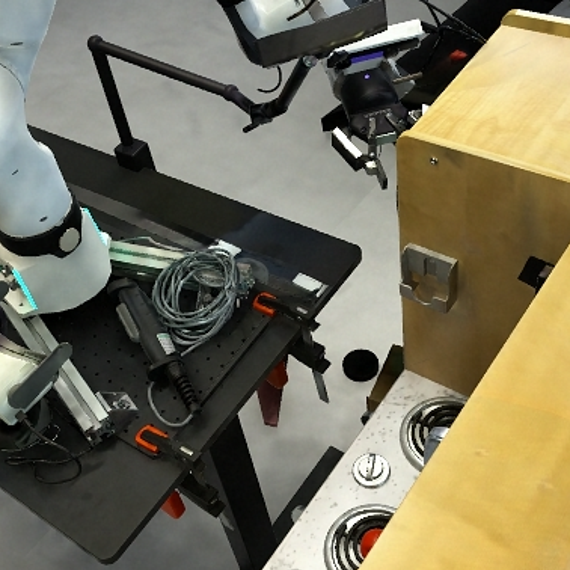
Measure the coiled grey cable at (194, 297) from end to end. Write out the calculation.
True size ≈ 12.7 cm
Opposite edges: (160, 315), (239, 275)
Size in pixels = √((239 - 160)² + (315 - 275)²) = 89 px
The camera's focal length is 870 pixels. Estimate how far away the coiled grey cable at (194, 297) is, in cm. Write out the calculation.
Depth = focal length · true size / size in pixels = 870 · 12.7 / 89 = 124.1 cm
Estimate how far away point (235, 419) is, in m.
1.34
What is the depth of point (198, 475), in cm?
111.7
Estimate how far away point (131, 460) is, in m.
1.14
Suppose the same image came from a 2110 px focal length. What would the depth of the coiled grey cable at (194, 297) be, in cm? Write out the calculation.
Depth = focal length · true size / size in pixels = 2110 · 12.7 / 89 = 301.1 cm
